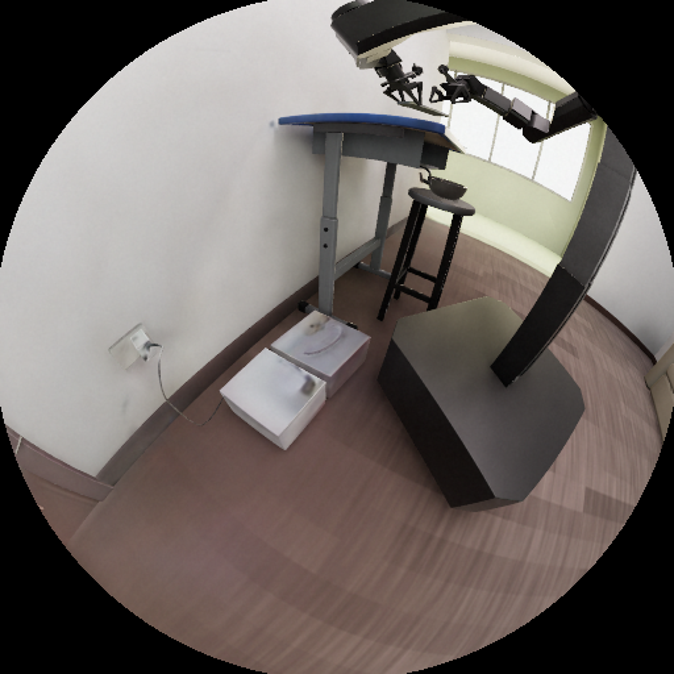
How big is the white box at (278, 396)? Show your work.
Physical span: about 25.9 cm
Edge pixels: (243, 368), (310, 422)
Apparent span = sqrt((310 - 243)^2 + (422 - 368)^2) = 86 px
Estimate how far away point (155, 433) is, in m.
0.583
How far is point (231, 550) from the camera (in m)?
0.405
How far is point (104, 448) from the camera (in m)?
0.402
